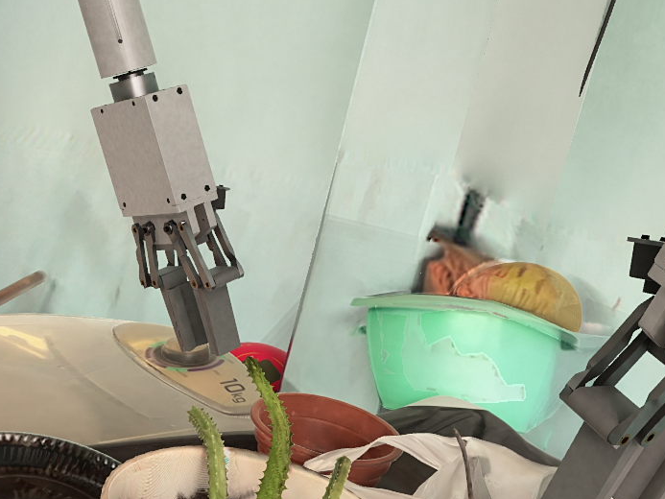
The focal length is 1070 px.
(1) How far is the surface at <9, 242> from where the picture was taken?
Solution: 254.1 cm.
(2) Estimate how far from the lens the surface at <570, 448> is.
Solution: 48.3 cm.
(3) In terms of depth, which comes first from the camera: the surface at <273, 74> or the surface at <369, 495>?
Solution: The surface at <369, 495>.
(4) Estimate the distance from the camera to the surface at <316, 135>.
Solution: 164.2 cm.
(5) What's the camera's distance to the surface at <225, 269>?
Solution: 84.4 cm.
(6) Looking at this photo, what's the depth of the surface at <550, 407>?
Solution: 118.7 cm.
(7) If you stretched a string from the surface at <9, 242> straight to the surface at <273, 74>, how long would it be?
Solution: 108.4 cm.
